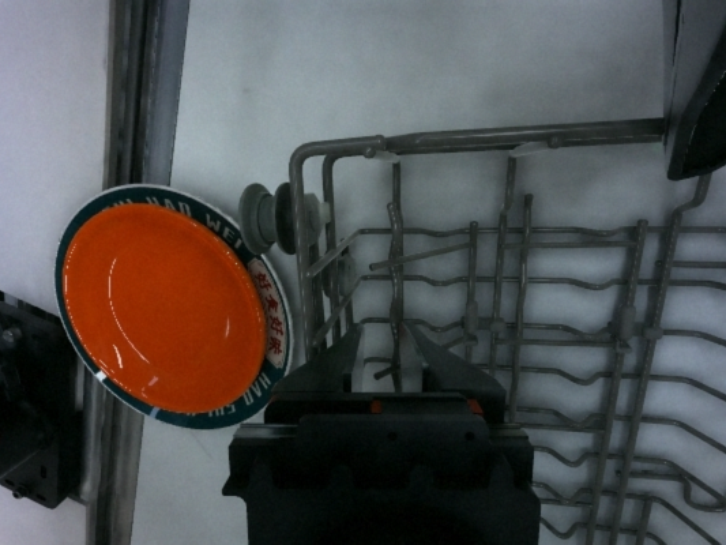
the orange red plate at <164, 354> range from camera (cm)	27.6
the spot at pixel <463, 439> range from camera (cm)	9.4
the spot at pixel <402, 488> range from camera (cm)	9.1
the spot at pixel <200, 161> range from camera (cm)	23.7
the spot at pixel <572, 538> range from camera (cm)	25.9
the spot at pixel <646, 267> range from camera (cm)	19.7
